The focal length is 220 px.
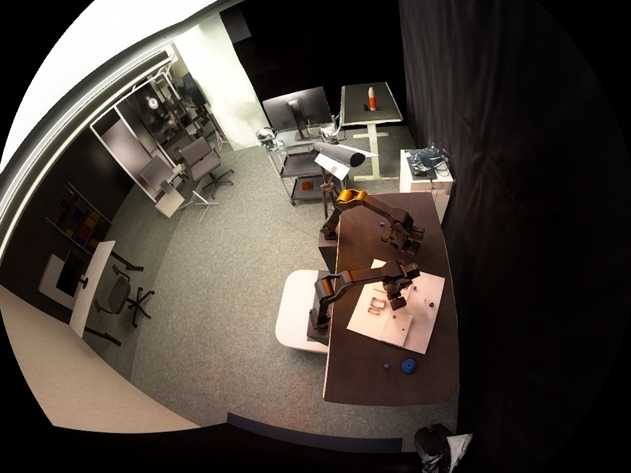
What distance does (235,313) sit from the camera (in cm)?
208.6

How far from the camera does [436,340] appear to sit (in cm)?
82.2

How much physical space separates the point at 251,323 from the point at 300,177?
1.824 metres

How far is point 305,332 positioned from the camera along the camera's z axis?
1540 millimetres

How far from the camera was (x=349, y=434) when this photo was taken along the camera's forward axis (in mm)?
1243

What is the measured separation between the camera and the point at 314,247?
7.544 ft

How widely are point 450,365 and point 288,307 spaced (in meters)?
1.249

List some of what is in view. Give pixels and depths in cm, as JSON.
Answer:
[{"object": "monitor", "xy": [305, 105], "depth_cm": 172.1}, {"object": "table", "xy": [355, 107], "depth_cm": 211.5}]

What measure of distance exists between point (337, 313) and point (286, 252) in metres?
1.403

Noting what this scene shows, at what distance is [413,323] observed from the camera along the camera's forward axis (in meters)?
0.892

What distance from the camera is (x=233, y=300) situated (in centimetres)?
217.8

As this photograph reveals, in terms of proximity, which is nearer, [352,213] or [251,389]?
[352,213]

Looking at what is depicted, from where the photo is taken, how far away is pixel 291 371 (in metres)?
1.654

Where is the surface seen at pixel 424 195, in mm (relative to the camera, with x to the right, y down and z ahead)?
(686, -257, 1269)

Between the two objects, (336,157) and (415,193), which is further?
(415,193)

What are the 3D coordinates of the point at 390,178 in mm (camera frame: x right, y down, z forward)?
(921, -703, 2555)

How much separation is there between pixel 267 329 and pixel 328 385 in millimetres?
1212

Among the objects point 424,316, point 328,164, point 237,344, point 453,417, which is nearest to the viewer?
point 328,164
